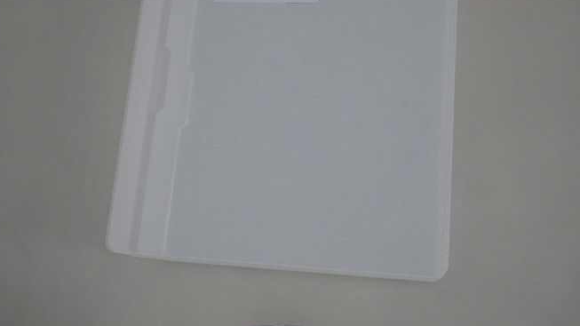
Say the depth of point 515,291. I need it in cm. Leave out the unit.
18.0
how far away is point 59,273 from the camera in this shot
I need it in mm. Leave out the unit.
210
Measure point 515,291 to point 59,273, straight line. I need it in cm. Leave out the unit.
14.5
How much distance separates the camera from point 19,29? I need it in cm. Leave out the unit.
23.5
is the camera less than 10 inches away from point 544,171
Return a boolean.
true
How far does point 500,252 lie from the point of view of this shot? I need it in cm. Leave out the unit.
18.3
